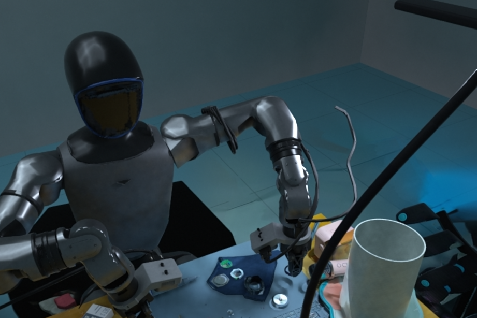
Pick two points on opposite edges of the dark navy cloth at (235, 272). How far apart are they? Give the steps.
Physical span ≈ 13.6 cm
Edges: (214, 267), (272, 281)
Span in the image = √((272 − 214)² + (281 − 267)²) = 60 px
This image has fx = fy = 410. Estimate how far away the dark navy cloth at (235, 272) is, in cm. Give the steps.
Depth = focal length × physical span / span in the image = 410 × 13.6 / 60 = 92.9 cm
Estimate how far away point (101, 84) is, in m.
0.589
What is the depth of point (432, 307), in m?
1.530
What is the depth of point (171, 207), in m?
1.647
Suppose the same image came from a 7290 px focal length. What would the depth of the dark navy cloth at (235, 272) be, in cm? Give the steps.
Depth = focal length × physical span / span in the image = 7290 × 13.6 / 60 = 1652.4 cm
